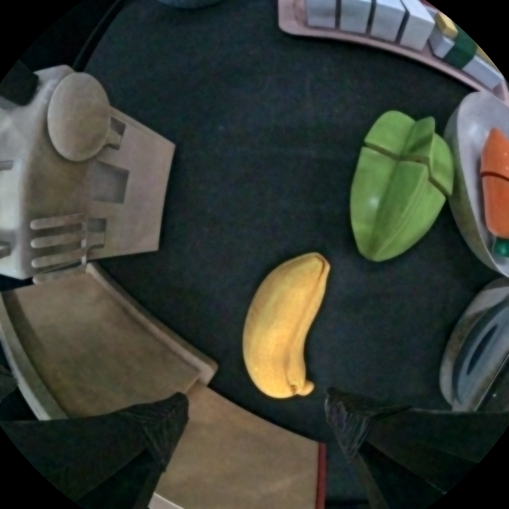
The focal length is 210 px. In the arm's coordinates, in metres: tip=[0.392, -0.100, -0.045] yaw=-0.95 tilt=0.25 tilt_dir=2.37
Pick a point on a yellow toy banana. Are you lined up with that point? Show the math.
Yellow toy banana: at (271, 305)
Spot straight below the gripper: (270, 363)
Gap right in the picture ≈ -0.001 m
Gap up in the picture ≈ 0.029 m
Picture right, in the arm's axes = (cos(yaw), sin(yaw)) = (cos(-0.95), sin(-0.95)) = (0.582, -0.813)
Picture up, in the arm's axes = (-sin(yaw), cos(yaw)) = (0.813, 0.582)
Move = gap right × picture right + gap up × picture up = -0.001 × (0.582, -0.813) + 0.029 × (0.813, 0.582) = (0.023, 0.018) m
New position = tip + move = (0.392, -0.100) + (0.023, 0.018) = (0.415, -0.082) m
Distance to move = √(0.023² + 0.018²) = 0.029 m
Lined up (within 0.02 m)? 0.029 ≥ 0.02, so no
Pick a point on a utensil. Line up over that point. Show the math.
Utensil: at (96, 238)
Spot straight below the gripper: (270, 363)
Gap right in the picture ≈ -0.075 m
Gap up in the picture ≈ 0.061 m
Picture right, in the arm's axes = (cos(yaw), sin(yaw)) = (cos(-0.95), sin(-0.95)) = (0.582, -0.813)
Picture up, in the arm's axes = (-sin(yaw), cos(yaw)) = (0.813, 0.582)
Move = gap right × picture right + gap up × picture up = -0.075 × (0.582, -0.813) + 0.061 × (0.813, 0.582) = (0.006, 0.096) m
New position = tip + move = (0.392, -0.100) + (0.006, 0.096) = (0.398, -0.004) m
Distance to move = √(0.006² + 0.096²) = 0.096 m
Lined up already (within 0.02 m)? 0.096 ≥ 0.02, so no
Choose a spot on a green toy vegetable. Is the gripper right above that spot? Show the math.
Green toy vegetable: at (383, 203)
Spot straight below the gripper: (270, 363)
Gap right in the picture ≈ 0.048 m
Gap up in the picture ≈ 0.075 m
Picture right, in the arm's axes = (cos(yaw), sin(yaw)) = (cos(-0.95), sin(-0.95)) = (0.582, -0.813)
Picture up, in the arm's axes = (-sin(yaw), cos(yaw)) = (0.813, 0.582)
Move = gap right × picture right + gap up × picture up = 0.048 × (0.582, -0.813) + 0.075 × (0.813, 0.582) = (0.089, 0.005) m
New position = tip + move = (0.392, -0.100) + (0.089, 0.005) = (0.481, -0.095) m
Distance to move = √(0.089² + 0.005²) = 0.089 m
Lined up (within 0.02 m)? 0.089 ≥ 0.02, so no
